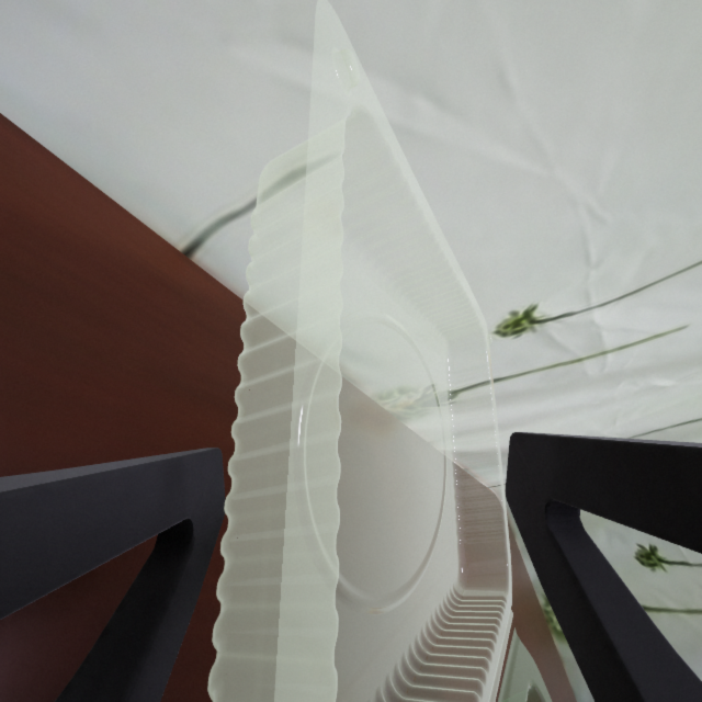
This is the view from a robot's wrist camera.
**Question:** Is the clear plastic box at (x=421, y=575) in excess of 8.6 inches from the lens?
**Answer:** Nope

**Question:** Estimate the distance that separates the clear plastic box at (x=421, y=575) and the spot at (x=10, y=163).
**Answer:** 8.6 inches

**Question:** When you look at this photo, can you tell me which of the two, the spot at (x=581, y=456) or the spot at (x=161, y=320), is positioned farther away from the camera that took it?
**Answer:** The spot at (x=161, y=320)

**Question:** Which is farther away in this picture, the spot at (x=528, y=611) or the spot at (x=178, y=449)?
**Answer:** The spot at (x=528, y=611)

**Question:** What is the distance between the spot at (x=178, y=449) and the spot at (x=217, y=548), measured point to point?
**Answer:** 1.5 inches

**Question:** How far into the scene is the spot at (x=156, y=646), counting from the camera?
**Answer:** 1.9 inches

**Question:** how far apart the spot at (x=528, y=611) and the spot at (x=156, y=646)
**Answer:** 22.8 inches

